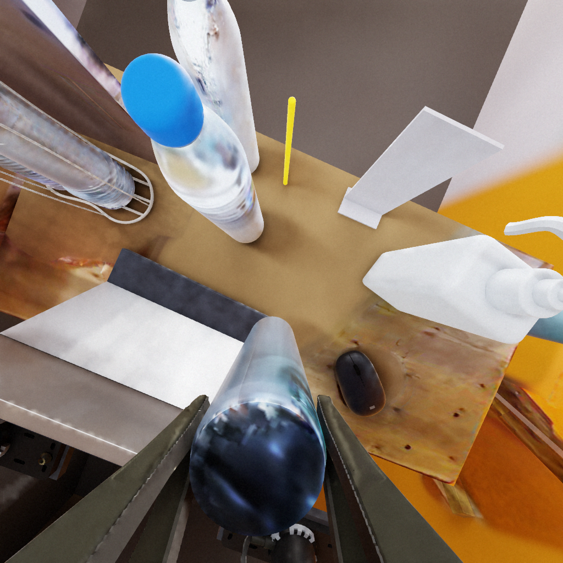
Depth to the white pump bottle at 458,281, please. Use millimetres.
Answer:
146
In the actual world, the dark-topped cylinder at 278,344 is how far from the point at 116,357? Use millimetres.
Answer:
202
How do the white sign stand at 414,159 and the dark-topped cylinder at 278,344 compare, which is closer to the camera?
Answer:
dark-topped cylinder
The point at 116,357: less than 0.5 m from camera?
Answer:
yep
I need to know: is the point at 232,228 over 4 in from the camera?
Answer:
yep
